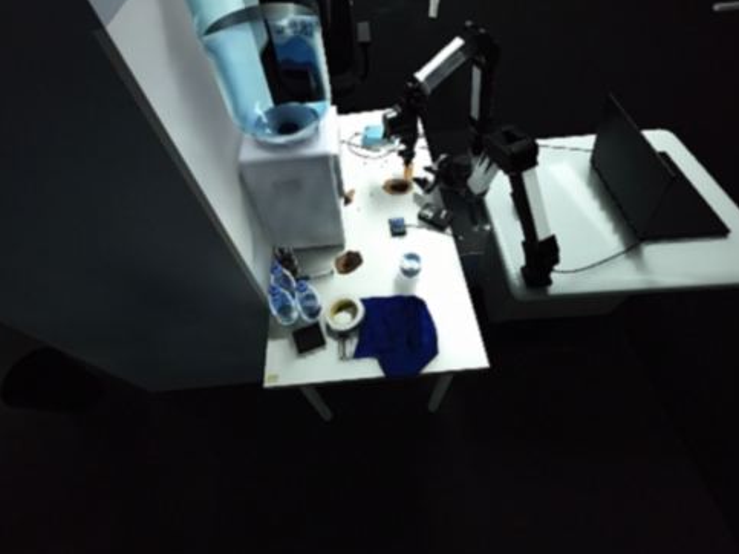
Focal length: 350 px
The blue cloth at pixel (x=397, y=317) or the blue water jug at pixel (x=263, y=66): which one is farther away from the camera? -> the blue cloth
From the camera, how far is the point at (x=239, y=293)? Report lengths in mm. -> 1003 mm
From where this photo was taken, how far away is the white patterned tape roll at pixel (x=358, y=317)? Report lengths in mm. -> 993 mm
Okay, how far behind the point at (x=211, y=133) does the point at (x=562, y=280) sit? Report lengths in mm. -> 311 mm
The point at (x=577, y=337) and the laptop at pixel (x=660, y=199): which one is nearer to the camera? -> the laptop at pixel (x=660, y=199)
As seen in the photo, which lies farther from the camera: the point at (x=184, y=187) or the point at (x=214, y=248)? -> the point at (x=214, y=248)
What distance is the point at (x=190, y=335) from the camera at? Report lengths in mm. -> 1207 mm
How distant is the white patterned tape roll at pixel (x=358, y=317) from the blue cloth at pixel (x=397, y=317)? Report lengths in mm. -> 113 mm
